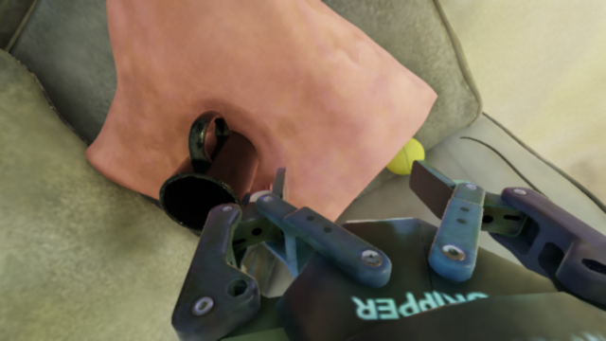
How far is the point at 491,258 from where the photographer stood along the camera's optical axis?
7.6cm

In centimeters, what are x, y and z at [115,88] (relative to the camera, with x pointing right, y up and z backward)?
(-32.0, 14.0, -38.7)

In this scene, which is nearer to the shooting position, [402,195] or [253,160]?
[253,160]

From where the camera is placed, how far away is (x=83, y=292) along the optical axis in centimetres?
30.3

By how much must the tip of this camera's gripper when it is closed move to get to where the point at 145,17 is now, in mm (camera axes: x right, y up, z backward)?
(-190, 152, -59)

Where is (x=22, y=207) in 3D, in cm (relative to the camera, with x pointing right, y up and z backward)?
(-35.4, -4.7, -28.7)

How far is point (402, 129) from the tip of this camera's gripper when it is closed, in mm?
176

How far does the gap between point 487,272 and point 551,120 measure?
1.07 m

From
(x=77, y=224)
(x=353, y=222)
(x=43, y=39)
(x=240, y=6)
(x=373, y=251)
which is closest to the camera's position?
(x=373, y=251)

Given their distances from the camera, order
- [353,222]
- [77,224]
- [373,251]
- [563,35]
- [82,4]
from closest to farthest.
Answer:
[373,251] < [353,222] < [77,224] < [82,4] < [563,35]

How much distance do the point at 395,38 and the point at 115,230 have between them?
504 mm

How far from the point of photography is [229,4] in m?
0.22

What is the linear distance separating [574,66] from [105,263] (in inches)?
48.94

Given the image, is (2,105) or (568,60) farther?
(568,60)

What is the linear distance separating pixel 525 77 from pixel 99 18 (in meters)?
1.06

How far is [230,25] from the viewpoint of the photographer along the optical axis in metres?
0.23

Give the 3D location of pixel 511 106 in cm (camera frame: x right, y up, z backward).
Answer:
(69.2, 21.2, -75.3)

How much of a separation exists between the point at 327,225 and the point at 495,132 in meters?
0.41

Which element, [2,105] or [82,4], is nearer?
[2,105]

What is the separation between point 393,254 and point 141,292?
0.41m

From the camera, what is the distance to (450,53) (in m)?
0.34

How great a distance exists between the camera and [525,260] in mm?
99

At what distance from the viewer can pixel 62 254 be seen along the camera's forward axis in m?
0.30

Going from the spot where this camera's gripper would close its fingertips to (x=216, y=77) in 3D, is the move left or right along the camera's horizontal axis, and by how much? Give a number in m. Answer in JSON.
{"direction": "left", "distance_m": 0.128}

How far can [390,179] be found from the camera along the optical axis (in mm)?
444

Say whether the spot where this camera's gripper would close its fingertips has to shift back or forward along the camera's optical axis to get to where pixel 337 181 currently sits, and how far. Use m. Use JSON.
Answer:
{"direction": "forward", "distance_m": 0.139}

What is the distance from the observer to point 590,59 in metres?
0.68
